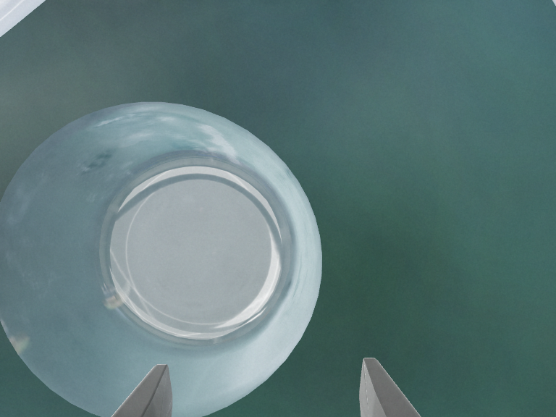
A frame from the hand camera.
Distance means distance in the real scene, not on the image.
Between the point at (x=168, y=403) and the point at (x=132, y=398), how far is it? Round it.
~2 cm
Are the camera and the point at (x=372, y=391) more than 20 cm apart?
No.
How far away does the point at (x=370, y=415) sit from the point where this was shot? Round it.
That's 12 cm.
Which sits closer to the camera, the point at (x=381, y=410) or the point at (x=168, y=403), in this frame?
The point at (x=381, y=410) is nearer the lens.
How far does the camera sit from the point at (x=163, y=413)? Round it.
Close to 13 cm.
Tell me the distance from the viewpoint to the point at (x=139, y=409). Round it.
12 cm.
